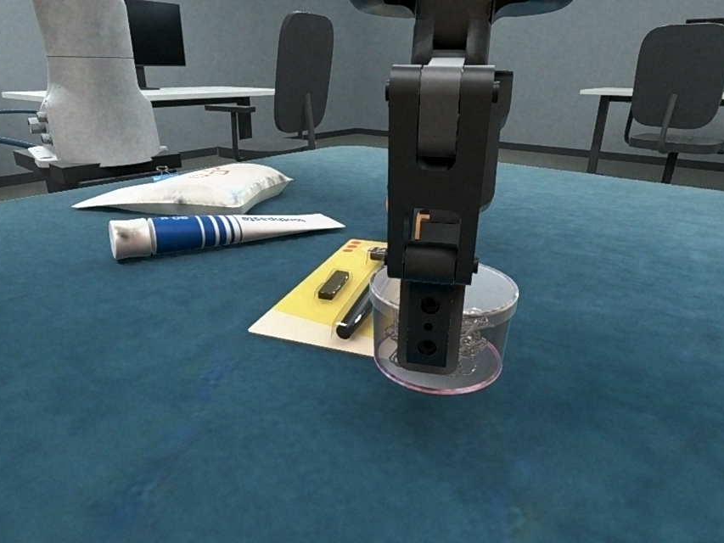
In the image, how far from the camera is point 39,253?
407 millimetres

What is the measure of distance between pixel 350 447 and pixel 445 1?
0.16 m

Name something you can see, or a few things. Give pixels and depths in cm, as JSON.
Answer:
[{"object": "white food bag", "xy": [210, 195], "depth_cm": 49.4}]

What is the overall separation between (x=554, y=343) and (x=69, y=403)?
25.3 centimetres

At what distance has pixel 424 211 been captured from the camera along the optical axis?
0.758 ft

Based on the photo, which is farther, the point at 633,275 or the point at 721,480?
the point at 633,275

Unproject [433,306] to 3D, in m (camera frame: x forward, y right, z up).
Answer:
(0.167, 0.024, -0.012)

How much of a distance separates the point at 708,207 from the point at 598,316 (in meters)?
0.37

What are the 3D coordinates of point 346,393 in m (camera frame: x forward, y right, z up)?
(0.239, -0.007, -0.059)

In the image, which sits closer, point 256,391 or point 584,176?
point 256,391

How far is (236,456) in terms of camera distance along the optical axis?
0.651 feet

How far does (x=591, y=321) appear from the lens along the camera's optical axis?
312 millimetres

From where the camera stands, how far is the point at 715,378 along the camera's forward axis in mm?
256

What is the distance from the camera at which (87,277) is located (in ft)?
1.19

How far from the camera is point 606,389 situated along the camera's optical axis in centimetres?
24.5

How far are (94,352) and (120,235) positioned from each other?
13.7cm

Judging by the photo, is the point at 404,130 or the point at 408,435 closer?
the point at 404,130

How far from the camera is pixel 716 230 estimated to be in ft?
1.62
